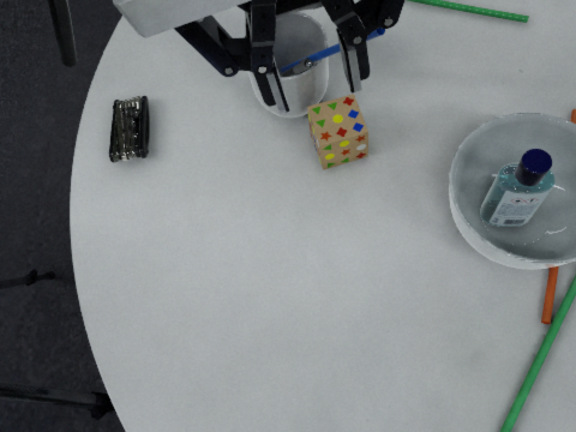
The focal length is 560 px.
(1) I'm wondering how far the small teal bottle at (525, 202) is from the green stick at (491, 12). Answer in meters. Tell me briefly.
Solution: Looks like 0.294 m.
(2) how far is it the spot at pixel (216, 124) to the colourful patterned cube at (342, 136)
Answer in meters. Tell me briefly.
Solution: Around 0.173 m.
(3) What depth does the camera see the colourful patterned cube at (342, 136) at, in meters? Answer in a sentence.
Solution: It's about 0.604 m away.
(4) Of the small teal bottle at (525, 202) and the spot at pixel (216, 124), which has the smaller depth? Reply in plain English.
Solution: The small teal bottle at (525, 202), by the look of it.
(5) Estimate the distance that separates the spot at pixel (265, 411) and the spot at pixel (94, 426). Answer in meters. Tell me briefly.
Solution: 0.889 m or so.
(6) What's the camera depth reading for the green stick at (491, 12), in meters? Answer in a sentence.
Solution: I'd say 0.708 m.
(7) Depth of the spot at pixel (40, 299) from the viewer, in meters? Answer in a sentence.
Solution: The depth is 1.415 m.
